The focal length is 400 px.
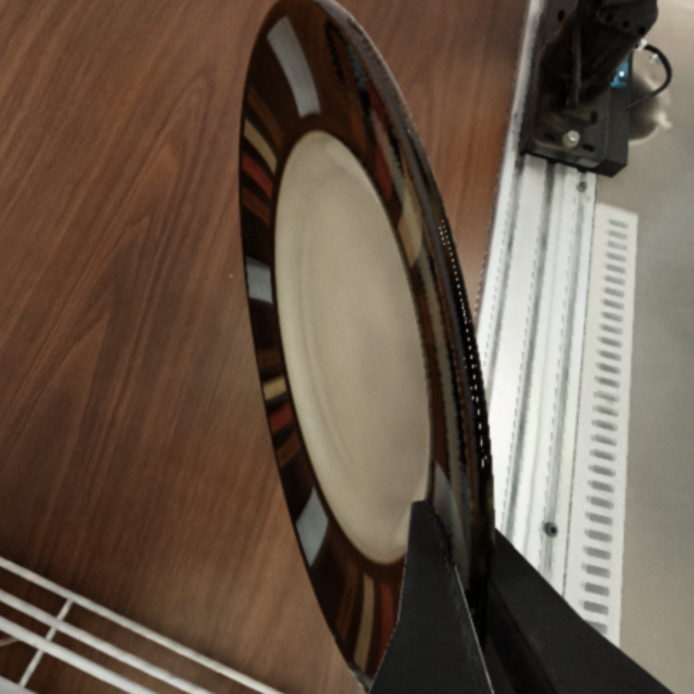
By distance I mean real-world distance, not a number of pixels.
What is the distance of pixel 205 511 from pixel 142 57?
1.240 ft

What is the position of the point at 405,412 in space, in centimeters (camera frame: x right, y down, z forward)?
(1.9, 1.9, 12.5)

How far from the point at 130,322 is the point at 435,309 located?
0.937 ft

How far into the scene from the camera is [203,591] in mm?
275

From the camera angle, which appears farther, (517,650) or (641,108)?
(641,108)

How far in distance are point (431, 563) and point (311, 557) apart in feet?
0.50

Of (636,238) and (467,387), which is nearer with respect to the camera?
(467,387)

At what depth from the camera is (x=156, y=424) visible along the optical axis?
0.29 metres

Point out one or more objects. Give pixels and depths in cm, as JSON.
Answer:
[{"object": "black-rimmed plate", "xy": [384, 262], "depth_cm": 12.0}]

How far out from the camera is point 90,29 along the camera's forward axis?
341 millimetres

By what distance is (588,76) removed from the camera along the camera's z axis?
0.31 m

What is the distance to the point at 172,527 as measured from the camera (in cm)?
28.0

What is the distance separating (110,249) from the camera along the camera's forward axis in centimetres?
30.8

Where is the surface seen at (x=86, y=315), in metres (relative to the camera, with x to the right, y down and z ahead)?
(-0.186, -0.027, 0.299)

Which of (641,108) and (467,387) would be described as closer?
(467,387)

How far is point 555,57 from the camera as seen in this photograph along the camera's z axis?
1.047 feet

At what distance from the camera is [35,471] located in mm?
281

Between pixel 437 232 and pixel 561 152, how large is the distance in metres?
0.35
